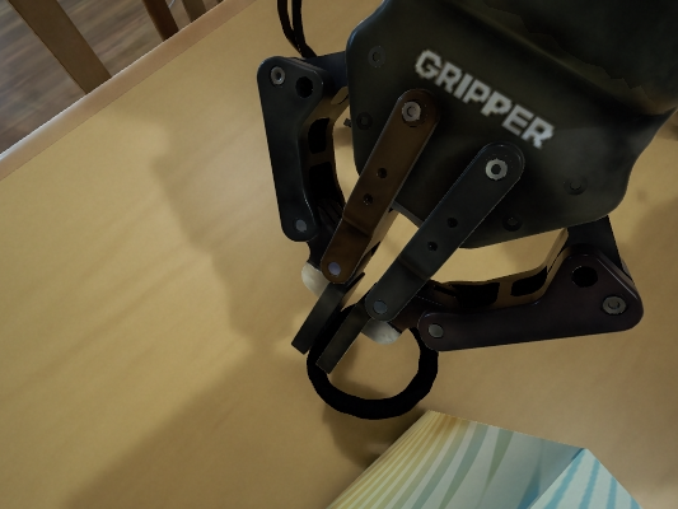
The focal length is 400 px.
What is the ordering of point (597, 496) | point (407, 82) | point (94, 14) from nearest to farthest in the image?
point (597, 496) < point (407, 82) < point (94, 14)

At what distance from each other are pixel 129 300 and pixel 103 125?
0.387 ft

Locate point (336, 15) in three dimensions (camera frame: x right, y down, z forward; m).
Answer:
(-0.002, -0.172, 0.288)

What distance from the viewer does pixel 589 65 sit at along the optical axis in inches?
2.90

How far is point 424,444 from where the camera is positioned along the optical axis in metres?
0.17

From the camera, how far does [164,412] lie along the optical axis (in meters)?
0.20

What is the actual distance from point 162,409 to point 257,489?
6.2 cm

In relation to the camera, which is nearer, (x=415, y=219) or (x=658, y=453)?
(x=415, y=219)

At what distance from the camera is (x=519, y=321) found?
0.11 meters

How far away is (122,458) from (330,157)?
0.18 meters

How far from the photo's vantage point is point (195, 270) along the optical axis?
8.89 inches

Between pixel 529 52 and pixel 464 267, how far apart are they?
15.4cm

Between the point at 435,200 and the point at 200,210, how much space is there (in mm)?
165

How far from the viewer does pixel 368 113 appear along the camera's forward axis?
0.377ft

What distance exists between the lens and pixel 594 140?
0.09 metres

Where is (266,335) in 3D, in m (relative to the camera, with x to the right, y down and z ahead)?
(-0.040, 0.044, 0.216)

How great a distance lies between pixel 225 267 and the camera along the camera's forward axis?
0.745 ft

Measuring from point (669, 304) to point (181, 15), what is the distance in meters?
1.48

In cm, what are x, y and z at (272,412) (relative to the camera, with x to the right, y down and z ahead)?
(-3.4, 8.1, 20.5)

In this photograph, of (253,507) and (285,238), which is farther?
(285,238)

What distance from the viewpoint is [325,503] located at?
7.61 inches

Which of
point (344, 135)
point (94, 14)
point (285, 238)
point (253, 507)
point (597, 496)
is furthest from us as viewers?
point (94, 14)

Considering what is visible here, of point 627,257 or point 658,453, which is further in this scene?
point 627,257
